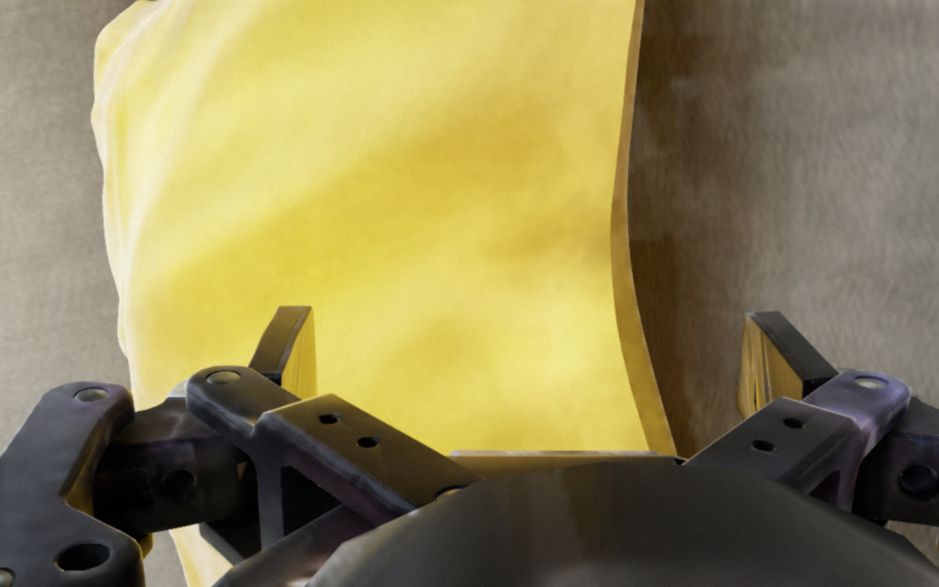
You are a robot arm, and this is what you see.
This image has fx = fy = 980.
The scene depth at pixel (286,94) is 11.2 inches.
Seen from the gripper's frame, the fingertips reach pixel (319,33) by moving 2.1 inches to the left, 2.2 inches up and 3.5 inches forward.
To be level with pixel (325,228), the gripper must still advance 2.5 inches.
To reach pixel (286,94), the hand has to go left.
The up/down offset of pixel (325,228) from the tool axis, in the gripper's own frame, is 0.3 inches up.
